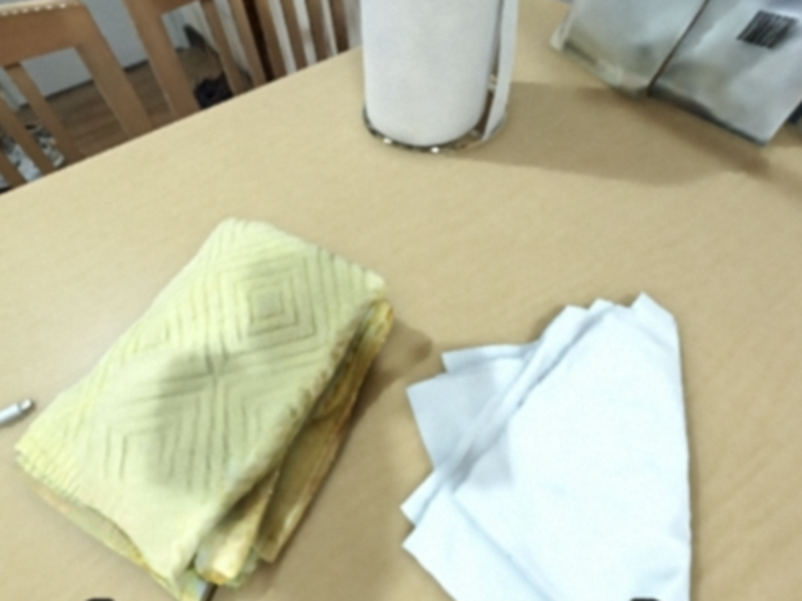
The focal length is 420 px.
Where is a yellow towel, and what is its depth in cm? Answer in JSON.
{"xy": [280, 374], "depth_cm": 26.7}
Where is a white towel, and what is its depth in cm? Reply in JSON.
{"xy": [540, 482], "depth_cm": 23.6}
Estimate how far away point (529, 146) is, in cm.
43.3
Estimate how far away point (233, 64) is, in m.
0.72
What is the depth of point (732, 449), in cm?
25.0
